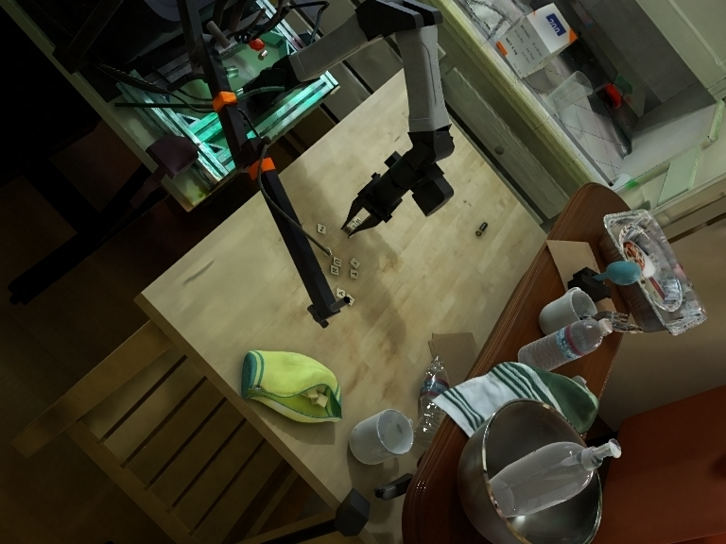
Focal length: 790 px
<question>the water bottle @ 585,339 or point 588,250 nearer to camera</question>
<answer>water bottle @ 585,339</answer>
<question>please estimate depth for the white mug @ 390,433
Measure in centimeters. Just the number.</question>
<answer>144</answer>
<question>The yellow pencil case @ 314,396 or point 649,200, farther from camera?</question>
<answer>point 649,200</answer>
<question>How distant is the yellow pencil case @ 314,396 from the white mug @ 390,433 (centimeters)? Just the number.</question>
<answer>17</answer>
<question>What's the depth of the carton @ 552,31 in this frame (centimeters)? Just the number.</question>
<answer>240</answer>
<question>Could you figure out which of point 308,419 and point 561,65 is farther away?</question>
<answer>point 561,65</answer>
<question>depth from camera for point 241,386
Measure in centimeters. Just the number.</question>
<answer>133</answer>
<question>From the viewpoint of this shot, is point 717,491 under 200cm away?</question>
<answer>no</answer>
